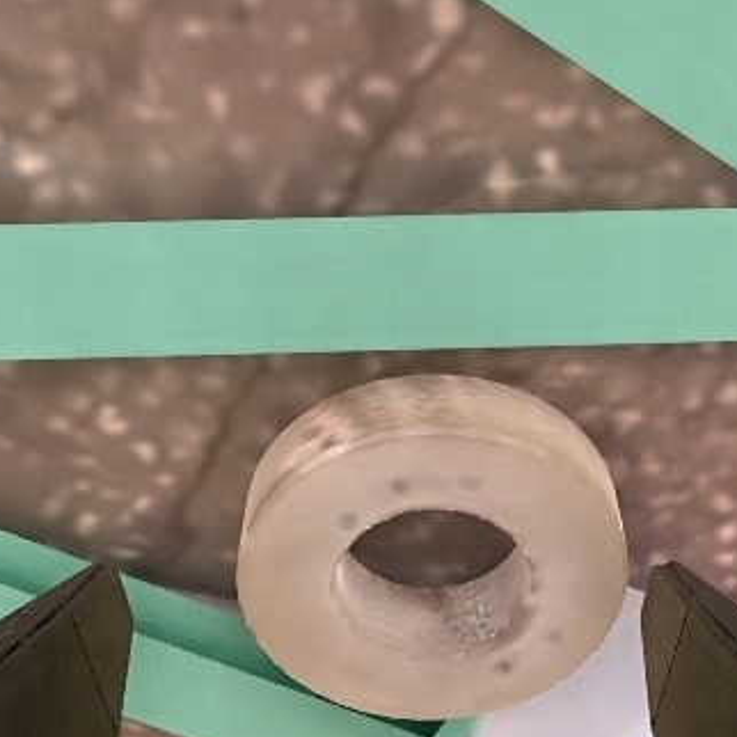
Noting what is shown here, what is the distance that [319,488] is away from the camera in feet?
0.473

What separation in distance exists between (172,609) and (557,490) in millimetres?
53

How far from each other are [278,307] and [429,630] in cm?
4.8

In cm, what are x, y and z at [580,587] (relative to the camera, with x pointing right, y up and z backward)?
(2.5, -2.5, -15.0)

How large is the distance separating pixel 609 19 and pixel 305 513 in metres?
0.061

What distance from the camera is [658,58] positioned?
125mm

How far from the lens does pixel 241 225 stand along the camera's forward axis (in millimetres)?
133

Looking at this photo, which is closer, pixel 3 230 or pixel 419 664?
pixel 3 230

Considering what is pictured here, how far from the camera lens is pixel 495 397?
0.146 m

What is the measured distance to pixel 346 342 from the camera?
0.140 metres

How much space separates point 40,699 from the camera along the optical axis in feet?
0.389

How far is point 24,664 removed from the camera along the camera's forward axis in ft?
0.376

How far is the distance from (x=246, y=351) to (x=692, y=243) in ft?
0.156

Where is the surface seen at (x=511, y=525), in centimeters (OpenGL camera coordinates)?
(1.6, -1.8, -14.6)

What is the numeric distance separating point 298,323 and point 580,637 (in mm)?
51

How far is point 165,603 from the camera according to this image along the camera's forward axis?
0.164 m

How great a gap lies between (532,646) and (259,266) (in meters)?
0.057

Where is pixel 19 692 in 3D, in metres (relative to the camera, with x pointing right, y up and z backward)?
(-0.030, -0.028, -0.113)

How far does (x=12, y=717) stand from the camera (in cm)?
11.2
